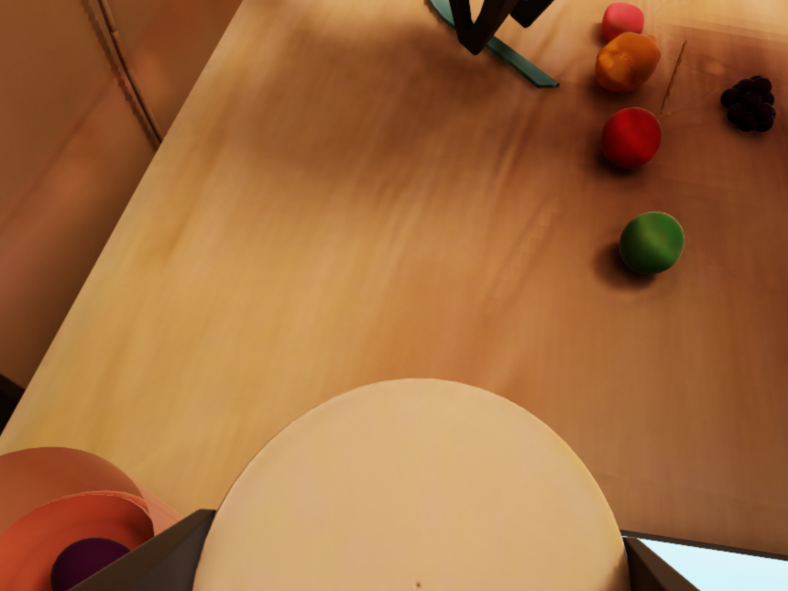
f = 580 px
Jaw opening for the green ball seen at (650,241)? Approximately 1.1 inches.
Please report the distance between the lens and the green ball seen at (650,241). Close to 10.0 inches.
